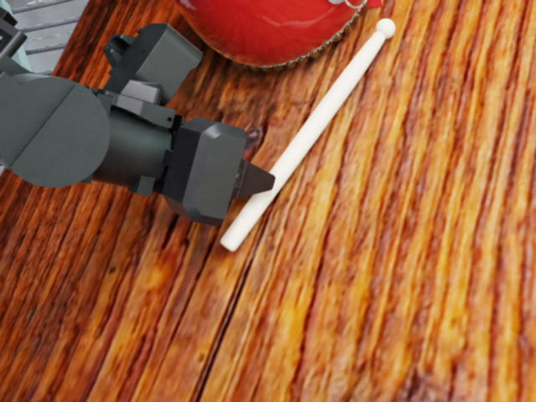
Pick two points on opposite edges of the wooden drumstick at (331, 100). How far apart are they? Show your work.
True size ≈ 22.4 cm
Opposite edges: (225, 247), (391, 20)
Size in the image = √((391 − 225)² + (247 − 20)²) = 281 px
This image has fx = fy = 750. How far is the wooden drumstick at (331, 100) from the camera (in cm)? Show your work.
Distance = focal length × true size ÷ size in the image = 750 × 22.4 ÷ 281 = 59.8 cm
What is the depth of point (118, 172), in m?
0.486
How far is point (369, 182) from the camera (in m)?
0.544
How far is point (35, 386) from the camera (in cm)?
60.1
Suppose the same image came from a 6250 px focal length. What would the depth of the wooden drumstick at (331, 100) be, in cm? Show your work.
Distance = focal length × true size ÷ size in the image = 6250 × 22.4 ÷ 281 = 498.2 cm
